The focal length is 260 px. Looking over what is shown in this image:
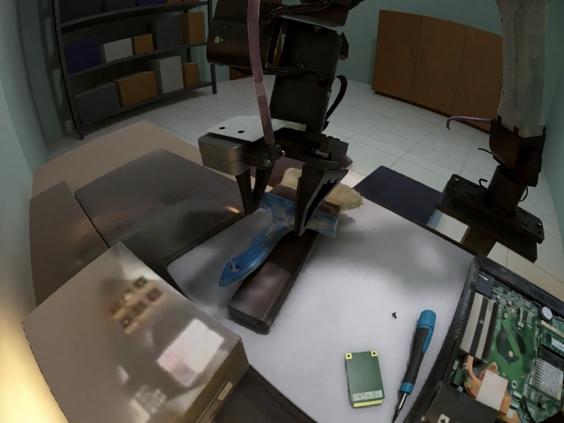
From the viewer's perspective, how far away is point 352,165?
1.11 metres

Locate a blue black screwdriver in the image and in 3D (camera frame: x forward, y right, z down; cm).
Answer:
(424, 335), at (20.2, 13.1, 11.4)

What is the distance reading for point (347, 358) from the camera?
0.20 meters

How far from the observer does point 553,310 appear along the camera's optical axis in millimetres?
186

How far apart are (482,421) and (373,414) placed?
3.68 inches

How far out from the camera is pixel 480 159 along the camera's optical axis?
1.27 meters

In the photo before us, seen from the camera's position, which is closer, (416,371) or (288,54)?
(416,371)

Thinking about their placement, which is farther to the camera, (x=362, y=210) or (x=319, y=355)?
(x=362, y=210)

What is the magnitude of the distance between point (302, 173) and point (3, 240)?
497mm

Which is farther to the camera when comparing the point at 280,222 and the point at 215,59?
the point at 280,222

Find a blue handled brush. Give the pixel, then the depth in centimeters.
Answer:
(272,233), 28.3 centimeters

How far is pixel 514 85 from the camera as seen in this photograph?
21.3cm

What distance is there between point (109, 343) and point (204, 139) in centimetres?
15.5

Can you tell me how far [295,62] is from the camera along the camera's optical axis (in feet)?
0.70

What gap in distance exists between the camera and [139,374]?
4.19 inches

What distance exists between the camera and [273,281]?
254mm

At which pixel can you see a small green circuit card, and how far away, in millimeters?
(357,366), 197 millimeters

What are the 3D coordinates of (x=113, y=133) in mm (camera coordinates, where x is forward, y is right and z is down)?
(659, -505, -235)

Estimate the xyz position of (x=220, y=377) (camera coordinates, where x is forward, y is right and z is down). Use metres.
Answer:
(0.123, -0.034, 0.091)

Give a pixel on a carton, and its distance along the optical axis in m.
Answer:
[168, 359], 0.116 m

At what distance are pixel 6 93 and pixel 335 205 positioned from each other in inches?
44.23
